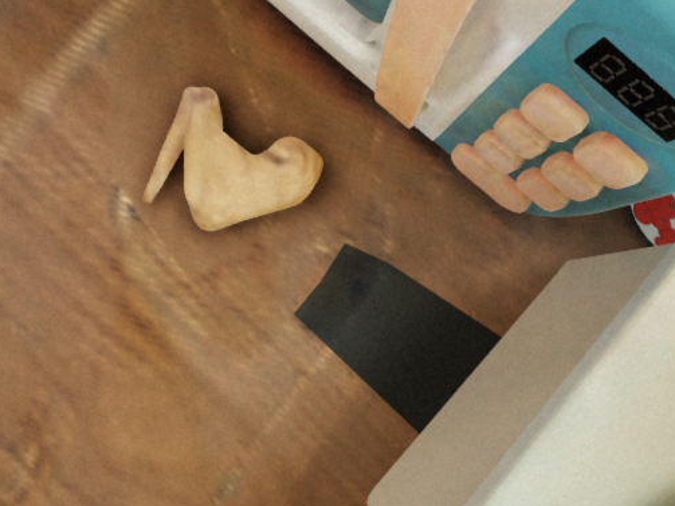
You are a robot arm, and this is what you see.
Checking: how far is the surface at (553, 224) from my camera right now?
0.270 meters.

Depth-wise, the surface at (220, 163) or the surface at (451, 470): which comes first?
The surface at (451, 470).

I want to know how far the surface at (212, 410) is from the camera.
0.249 meters.

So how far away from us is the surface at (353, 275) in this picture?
0.259 meters.

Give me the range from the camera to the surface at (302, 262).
0.258 meters.

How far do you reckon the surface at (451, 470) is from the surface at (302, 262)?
0.102 meters.

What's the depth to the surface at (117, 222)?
0.253 meters.

